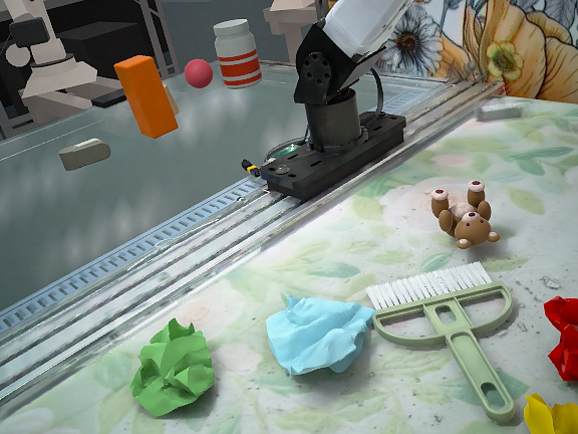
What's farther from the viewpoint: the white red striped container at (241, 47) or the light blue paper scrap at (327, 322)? That's the white red striped container.
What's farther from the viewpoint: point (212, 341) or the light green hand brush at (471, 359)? That's point (212, 341).
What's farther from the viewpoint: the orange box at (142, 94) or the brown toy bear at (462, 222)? That's the orange box.
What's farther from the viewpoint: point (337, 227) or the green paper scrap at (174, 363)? That's point (337, 227).
